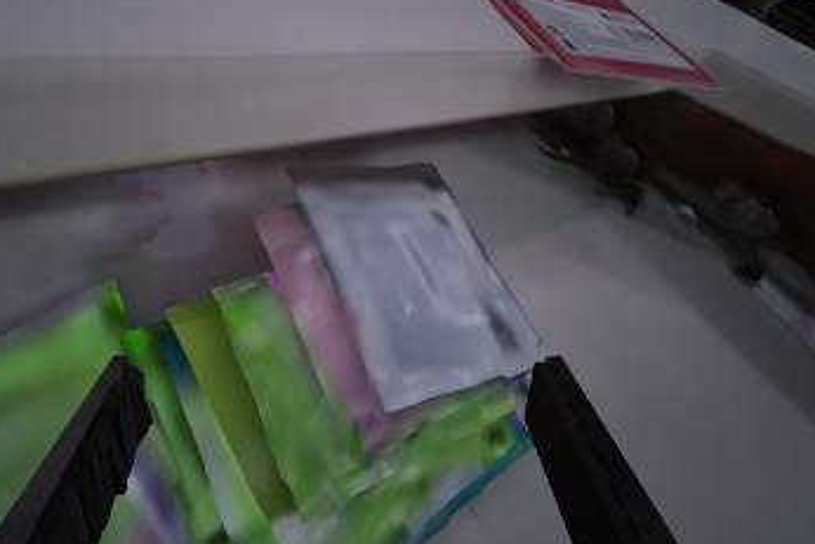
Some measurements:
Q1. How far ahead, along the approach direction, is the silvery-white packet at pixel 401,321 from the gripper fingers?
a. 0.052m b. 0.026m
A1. a

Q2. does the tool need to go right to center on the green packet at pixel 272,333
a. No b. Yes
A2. a

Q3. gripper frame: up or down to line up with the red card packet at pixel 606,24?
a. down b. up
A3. b

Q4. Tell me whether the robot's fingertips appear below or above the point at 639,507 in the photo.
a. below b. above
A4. b

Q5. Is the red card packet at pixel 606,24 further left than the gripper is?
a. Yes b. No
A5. b

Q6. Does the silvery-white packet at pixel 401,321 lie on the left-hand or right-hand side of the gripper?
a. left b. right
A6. b

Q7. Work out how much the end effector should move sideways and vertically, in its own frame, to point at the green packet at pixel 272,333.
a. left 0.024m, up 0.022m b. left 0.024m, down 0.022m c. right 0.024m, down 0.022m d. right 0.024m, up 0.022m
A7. b

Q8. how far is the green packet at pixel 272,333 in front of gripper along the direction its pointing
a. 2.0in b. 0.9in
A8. a

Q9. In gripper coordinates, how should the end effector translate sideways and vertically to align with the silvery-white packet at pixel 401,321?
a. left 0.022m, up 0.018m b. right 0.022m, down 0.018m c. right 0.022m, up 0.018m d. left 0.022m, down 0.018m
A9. b

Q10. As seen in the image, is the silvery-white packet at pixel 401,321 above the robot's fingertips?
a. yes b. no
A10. a

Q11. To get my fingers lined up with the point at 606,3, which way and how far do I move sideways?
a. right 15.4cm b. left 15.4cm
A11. a

